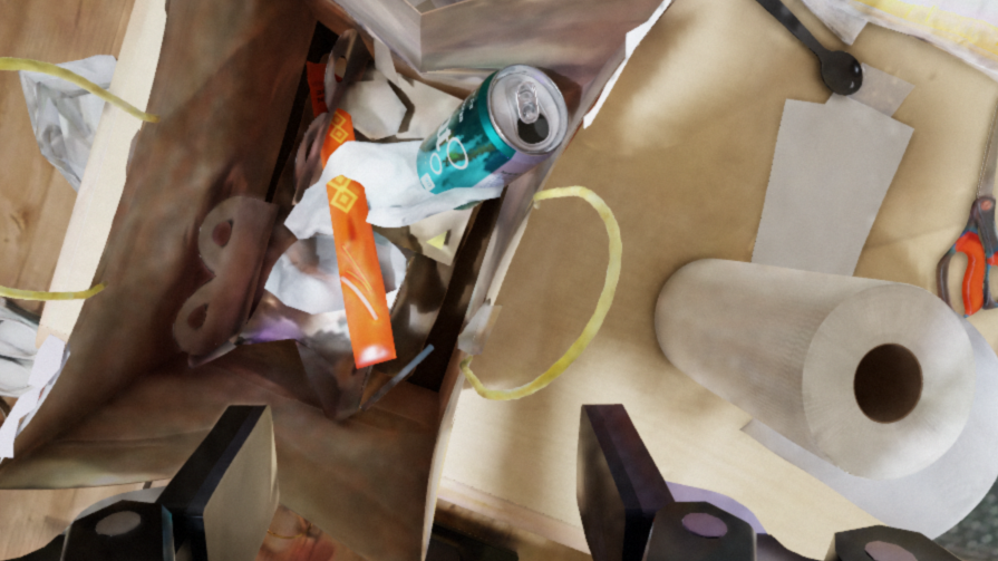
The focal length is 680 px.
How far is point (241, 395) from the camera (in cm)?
45.4
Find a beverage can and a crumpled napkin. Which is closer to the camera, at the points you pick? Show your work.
Beverage can: pixel (476, 131), depth ~ 38.5 cm
Crumpled napkin: pixel (378, 173), depth ~ 45.7 cm
Depths: 38.5 < 45.7
Closer to the camera: beverage can
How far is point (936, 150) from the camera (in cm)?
64.4
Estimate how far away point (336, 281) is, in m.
0.437
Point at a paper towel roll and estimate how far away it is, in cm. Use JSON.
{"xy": [851, 422], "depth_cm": 39.6}
